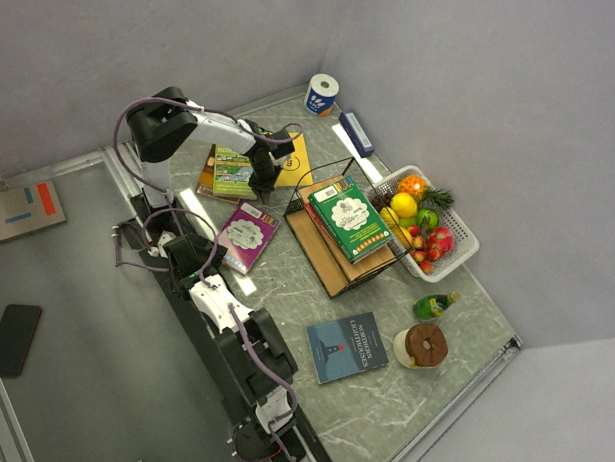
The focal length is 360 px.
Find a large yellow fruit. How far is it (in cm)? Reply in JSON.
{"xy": [411, 209], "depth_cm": 108.8}
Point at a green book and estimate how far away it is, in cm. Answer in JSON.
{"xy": [357, 232], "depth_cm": 89.4}
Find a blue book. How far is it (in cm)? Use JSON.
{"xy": [331, 343], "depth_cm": 97.3}
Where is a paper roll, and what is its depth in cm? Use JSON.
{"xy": [318, 91], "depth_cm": 123.5}
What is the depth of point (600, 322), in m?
0.913
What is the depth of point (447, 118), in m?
1.023
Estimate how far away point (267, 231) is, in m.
1.054
